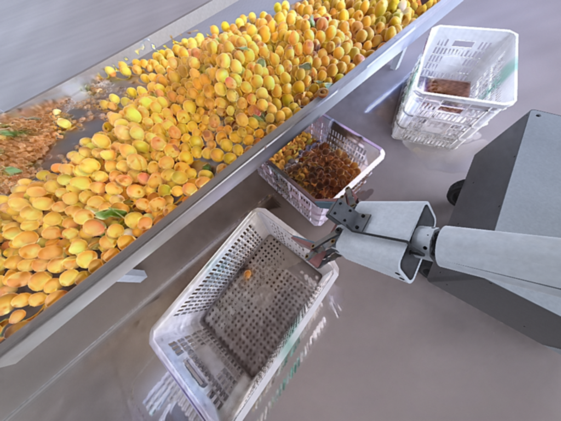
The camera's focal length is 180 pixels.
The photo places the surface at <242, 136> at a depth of 580mm.
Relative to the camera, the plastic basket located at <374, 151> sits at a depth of 725mm.
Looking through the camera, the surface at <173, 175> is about 517mm away.
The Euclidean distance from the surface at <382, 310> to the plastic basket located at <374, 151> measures 631mm.
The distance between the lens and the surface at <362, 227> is 225mm.
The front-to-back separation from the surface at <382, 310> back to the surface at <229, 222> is 236mm.
